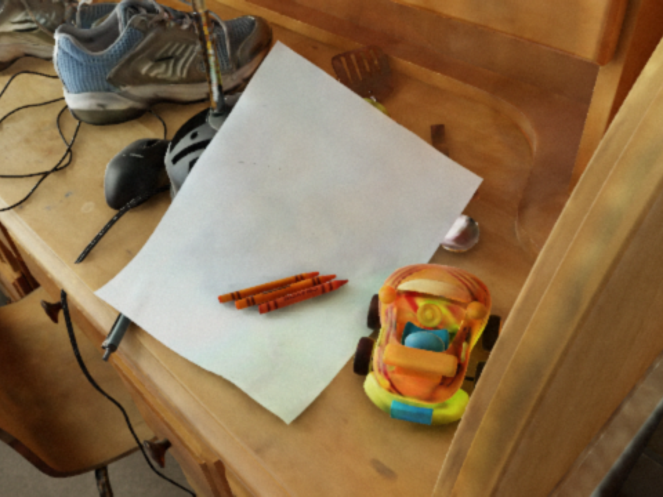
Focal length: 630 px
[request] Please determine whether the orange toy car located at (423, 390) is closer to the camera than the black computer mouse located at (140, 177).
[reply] yep
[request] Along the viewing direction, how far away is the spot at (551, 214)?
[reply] 21.8 inches
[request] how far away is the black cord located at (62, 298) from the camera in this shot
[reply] 22.6 inches
